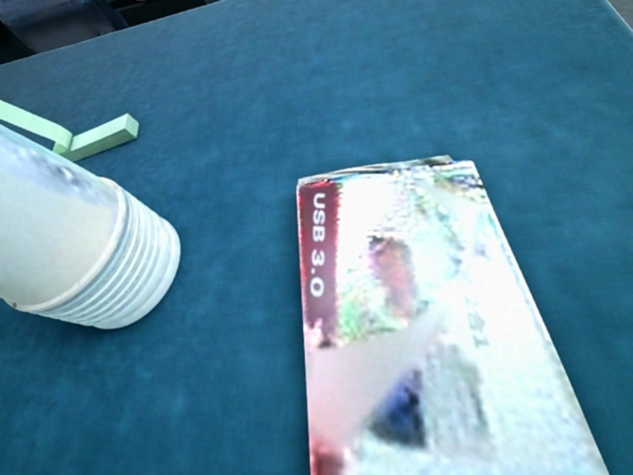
The distance from the camera to the spot at pixel (x=397, y=265) comes out to 11.6 cm.
Out of the spot at pixel (x=71, y=11) and the spot at pixel (x=335, y=215), the one further from the camera is the spot at pixel (x=71, y=11).
distance from the spot at pixel (x=100, y=20) to the spot at pixel (x=346, y=239) is roughly 62.5 cm
The estimated depth of the spot at pixel (x=100, y=20) from the camera is 45.9 cm.
In camera coordinates, the spot at pixel (x=154, y=232) has a depth of 15.4 cm.
The distance from the spot at pixel (x=71, y=11) to the spot at pixel (x=154, y=232) is 56.5 cm.
